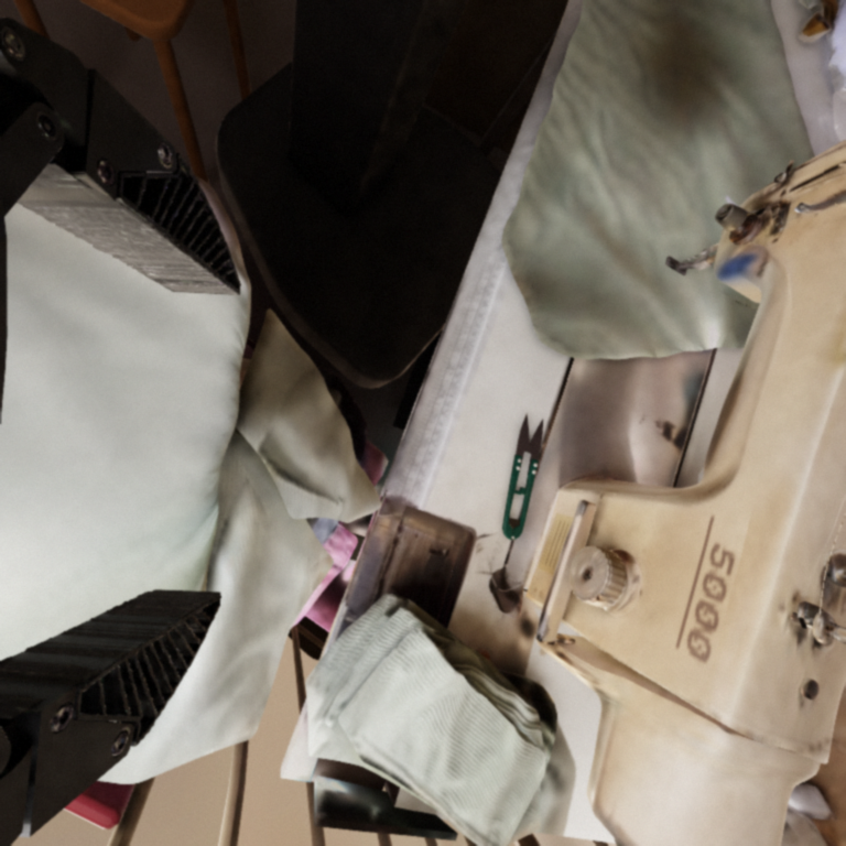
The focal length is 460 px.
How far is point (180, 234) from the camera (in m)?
0.132
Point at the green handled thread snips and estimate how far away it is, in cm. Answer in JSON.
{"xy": [524, 445], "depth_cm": 47.3}
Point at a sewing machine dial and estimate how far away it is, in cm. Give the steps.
Location: (589, 575)
Endpoints: (570, 567), (625, 585)
Apparent span = sqrt((625 - 570)^2 + (585 - 567)^2) = 58 px
Actual span: about 4.7 cm
Depth = focal length * actual span / apparent span = 460 * 4.7 / 58 = 37.3 cm
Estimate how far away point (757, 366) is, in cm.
35.7
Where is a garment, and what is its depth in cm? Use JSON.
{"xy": [273, 422], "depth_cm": 28.7}
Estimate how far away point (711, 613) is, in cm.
30.1
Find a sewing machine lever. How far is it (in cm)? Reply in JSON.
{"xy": [559, 581], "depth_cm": 39.5}
